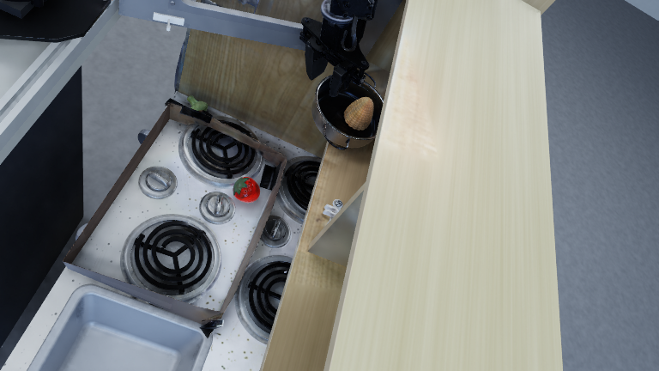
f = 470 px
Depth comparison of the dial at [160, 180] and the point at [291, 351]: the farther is the dial at [160, 180].
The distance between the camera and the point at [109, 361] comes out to 63.7cm.
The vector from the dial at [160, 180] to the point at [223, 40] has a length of 22.6cm.
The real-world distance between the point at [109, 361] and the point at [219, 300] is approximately 16.2cm.
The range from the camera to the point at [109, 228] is 65.6cm.
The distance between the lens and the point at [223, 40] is 69.8cm.
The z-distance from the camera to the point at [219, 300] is 66.7cm.
